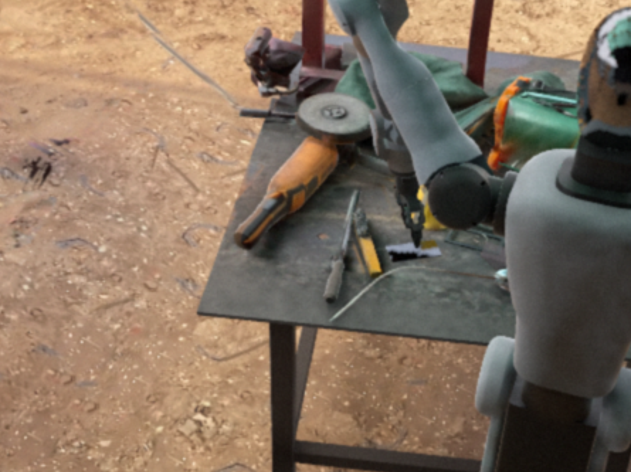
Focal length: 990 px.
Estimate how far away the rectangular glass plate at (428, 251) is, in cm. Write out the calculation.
True size ≈ 10.8 cm
Opposite edges: (388, 254), (438, 247)
Size in pixels = sqrt((438 - 388)^2 + (254 - 247)^2) = 50 px
Depth = focal length * true size / size in pixels = 990 * 10.8 / 50 = 213.8 cm
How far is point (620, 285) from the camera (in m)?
1.443
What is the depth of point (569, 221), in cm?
141.6
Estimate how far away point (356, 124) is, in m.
2.274
